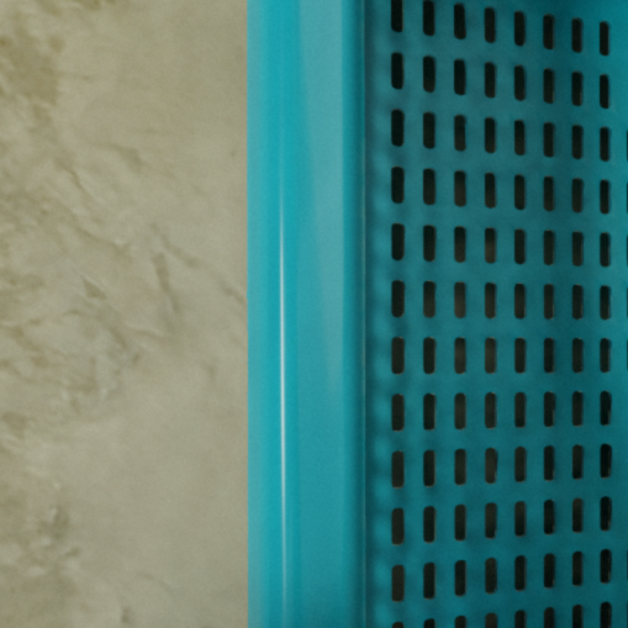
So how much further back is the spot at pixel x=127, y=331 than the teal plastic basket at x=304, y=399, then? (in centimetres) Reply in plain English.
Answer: The depth of the spot at pixel x=127, y=331 exceeds that of the teal plastic basket at x=304, y=399 by 11.6 centimetres.
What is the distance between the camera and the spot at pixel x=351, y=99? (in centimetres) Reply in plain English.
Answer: The camera is separated from the spot at pixel x=351, y=99 by 9.1 centimetres.
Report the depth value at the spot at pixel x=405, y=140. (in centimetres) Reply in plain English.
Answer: Looking through the camera, the spot at pixel x=405, y=140 is about 20.2 centimetres away.
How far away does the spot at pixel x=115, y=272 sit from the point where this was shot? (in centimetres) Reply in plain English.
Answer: Seen from the camera, the spot at pixel x=115, y=272 lies at a depth of 20.3 centimetres.
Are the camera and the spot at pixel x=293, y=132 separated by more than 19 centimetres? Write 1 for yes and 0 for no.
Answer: 0
